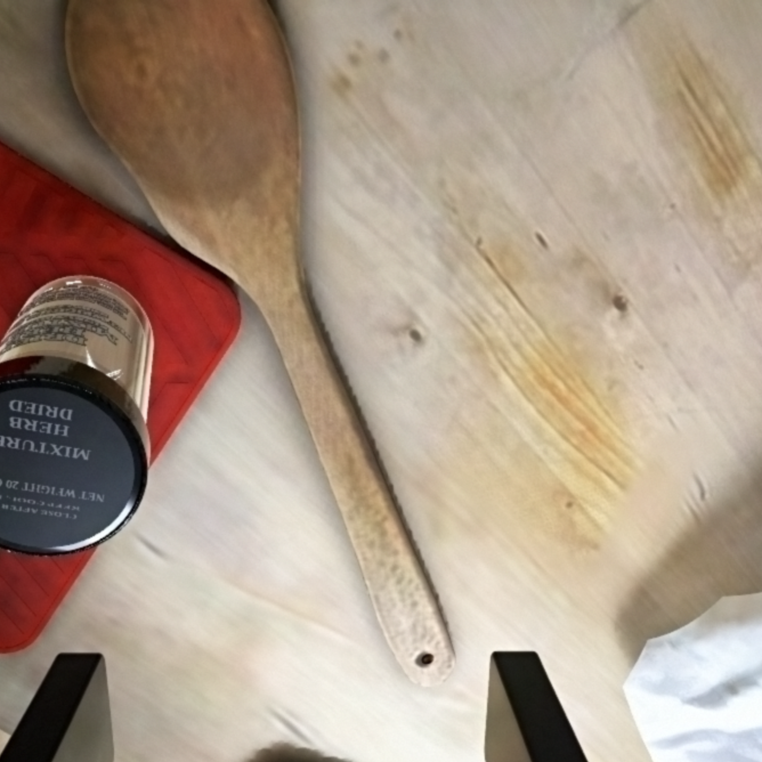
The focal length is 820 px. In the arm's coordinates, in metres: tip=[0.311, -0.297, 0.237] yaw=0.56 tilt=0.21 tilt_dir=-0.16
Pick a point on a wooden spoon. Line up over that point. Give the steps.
Wooden spoon: pixel (229, 168)
Where the gripper would land: (235, 337)
Offset right in the picture: about 0.000 m
Offset up in the picture: about 0.062 m
Picture right, in the arm's axes = (cos(yaw), sin(yaw)) = (cos(0.56), sin(0.56)) = (0.847, 0.531)
Picture up, in the arm's axes = (-sin(yaw), cos(yaw)) = (-0.531, 0.847)
Move = offset right * picture right + offset up * picture up = 0.000 * (0.847, 0.531) + 0.062 * (-0.531, 0.847) = (-0.033, 0.053) m
New position = tip + move = (0.311, -0.297) + (-0.033, 0.053) = (0.278, -0.244) m
Length of the move = sqrt((-0.033)^2 + 0.053^2) = 0.062 m
Lined up before moving (within 0.02 m)? 0.062 >= 0.02, so no
